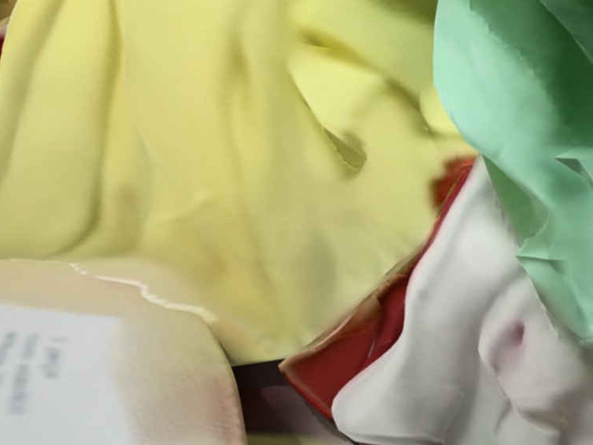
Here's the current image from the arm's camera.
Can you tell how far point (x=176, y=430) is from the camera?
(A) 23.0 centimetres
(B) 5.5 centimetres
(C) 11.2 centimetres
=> A
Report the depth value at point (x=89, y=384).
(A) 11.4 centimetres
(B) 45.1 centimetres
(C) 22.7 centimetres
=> C
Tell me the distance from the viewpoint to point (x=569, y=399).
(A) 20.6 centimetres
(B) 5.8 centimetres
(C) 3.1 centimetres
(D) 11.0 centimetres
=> A
